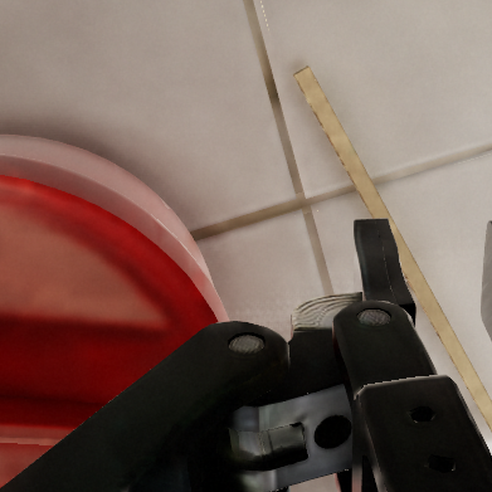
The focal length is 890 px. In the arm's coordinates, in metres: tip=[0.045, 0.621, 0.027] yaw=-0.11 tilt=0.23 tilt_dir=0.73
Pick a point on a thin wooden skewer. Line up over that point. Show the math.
Thin wooden skewer: at (429, 303)
Spot straight below the gripper: (339, 190)
Gap right in the picture ≈ 0.026 m
Gap up in the picture ≈ -0.035 m
Picture right, in the arm's axes = (cos(yaw), sin(yaw)) = (cos(-0.11), sin(-0.11)) = (0.994, -0.110)
Picture up, in the arm's axes = (-sin(yaw), cos(yaw)) = (0.110, 0.994)
Move = gap right × picture right + gap up × picture up = 0.026 × (0.994, -0.110) + (-0.035) × (0.110, 0.994) = (0.022, -0.038) m
New position = tip + move = (0.045, 0.621) + (0.022, -0.038) = (0.067, 0.583) m
Distance to move = √(0.022² + (-0.038)²) = 0.044 m
Lined up to begin with (within 0.02 m)? 0.044 ≥ 0.02, so no
